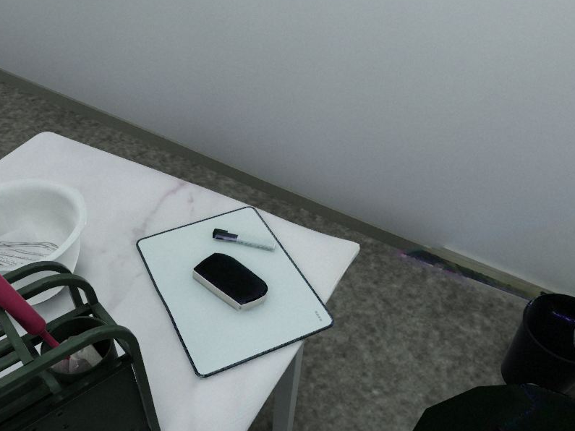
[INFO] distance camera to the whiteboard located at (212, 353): 0.78 m.
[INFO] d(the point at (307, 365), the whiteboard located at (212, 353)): 0.85 m.
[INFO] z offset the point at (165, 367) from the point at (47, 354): 0.29 m.
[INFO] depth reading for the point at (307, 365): 1.58 m.
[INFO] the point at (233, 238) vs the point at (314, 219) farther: The point at (314, 219).
